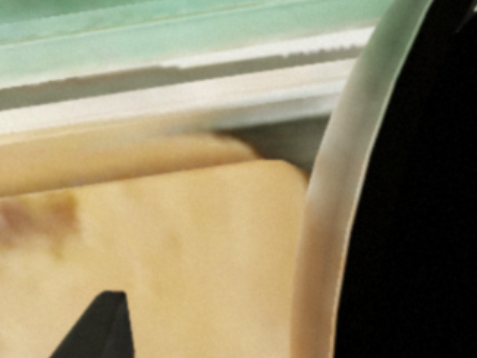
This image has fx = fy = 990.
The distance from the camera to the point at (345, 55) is 25 cm.
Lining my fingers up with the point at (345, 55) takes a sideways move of 1 cm right.
